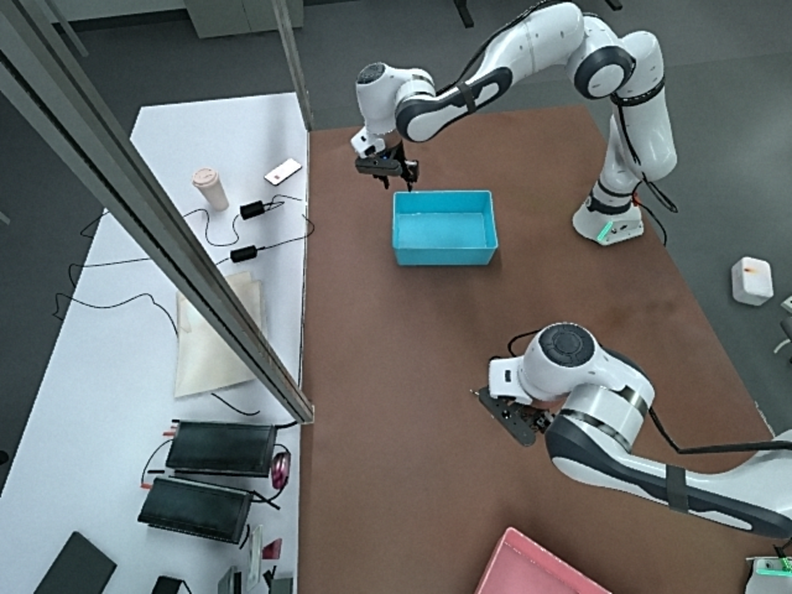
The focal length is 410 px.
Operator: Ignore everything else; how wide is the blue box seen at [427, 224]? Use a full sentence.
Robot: The true width of the blue box seen at [427, 224] is 1.1 feet.
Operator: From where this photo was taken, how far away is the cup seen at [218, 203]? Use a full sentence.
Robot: The scene depth at the cup seen at [218, 203] is 4.8 feet.
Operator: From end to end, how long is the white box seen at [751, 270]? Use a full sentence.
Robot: From one end to the other, the white box seen at [751, 270] is roughly 0.8 feet.
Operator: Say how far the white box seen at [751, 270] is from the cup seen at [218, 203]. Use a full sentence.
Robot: distance from the white box seen at [751, 270] to the cup seen at [218, 203] is roughly 8.1 feet
